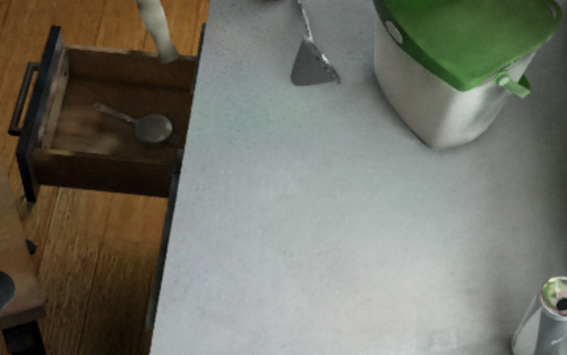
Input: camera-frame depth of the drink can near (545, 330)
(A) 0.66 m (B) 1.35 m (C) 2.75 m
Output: (B)
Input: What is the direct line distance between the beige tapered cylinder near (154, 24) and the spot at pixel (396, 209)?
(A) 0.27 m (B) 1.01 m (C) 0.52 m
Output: (C)
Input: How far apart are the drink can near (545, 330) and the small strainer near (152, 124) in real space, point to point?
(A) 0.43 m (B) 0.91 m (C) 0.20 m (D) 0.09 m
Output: (B)
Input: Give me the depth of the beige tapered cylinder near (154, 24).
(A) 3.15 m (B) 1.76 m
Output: (B)
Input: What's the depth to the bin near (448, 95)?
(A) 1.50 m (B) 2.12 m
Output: (A)
